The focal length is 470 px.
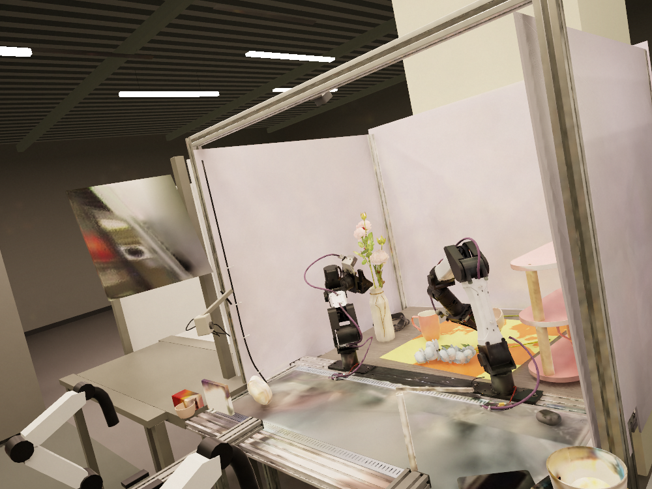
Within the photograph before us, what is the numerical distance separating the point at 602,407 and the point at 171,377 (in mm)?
1778

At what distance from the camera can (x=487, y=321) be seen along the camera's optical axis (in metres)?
1.378

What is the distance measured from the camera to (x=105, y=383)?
2.273 m

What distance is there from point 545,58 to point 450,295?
3.120 ft

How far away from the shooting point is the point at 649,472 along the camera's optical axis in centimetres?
200.6

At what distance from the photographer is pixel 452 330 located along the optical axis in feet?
6.577

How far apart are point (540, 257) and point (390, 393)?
63.5 centimetres

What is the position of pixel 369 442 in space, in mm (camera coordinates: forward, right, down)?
(1273, 118, 536)

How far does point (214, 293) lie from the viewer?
1958 mm

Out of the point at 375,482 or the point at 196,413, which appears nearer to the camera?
the point at 375,482

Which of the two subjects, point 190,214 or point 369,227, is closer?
point 190,214

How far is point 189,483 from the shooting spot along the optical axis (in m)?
0.661

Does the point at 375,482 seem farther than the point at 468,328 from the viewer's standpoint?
No

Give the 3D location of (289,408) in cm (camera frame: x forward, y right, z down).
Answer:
(158.2, -12.2, 55.3)

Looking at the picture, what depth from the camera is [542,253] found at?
1460mm

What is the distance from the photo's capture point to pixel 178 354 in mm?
2510

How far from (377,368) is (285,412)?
39.8cm
